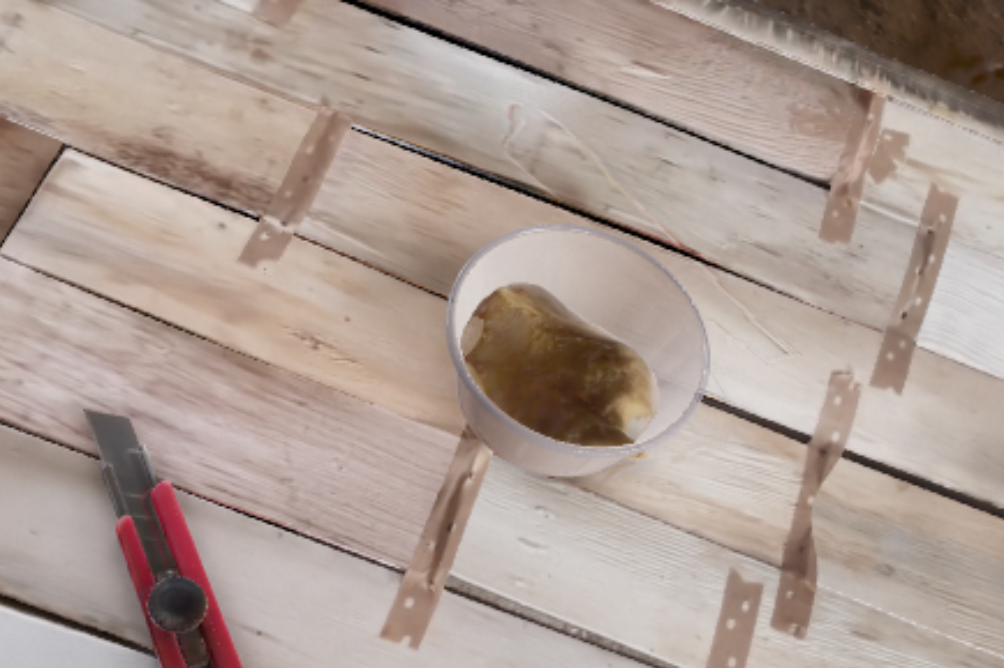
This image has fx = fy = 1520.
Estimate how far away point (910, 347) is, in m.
0.785
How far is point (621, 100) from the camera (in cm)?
80.3
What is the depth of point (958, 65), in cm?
210.3
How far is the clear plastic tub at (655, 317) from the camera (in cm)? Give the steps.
True size ≈ 11.5 cm
Opposite edges: (556, 224), (601, 471)
Size in the image = √((601 − 556)² + (471 − 224)²) = 251 px
Depth = focal length × true size ÷ size in the image = 1520 × 11.5 ÷ 251 = 69.6 cm
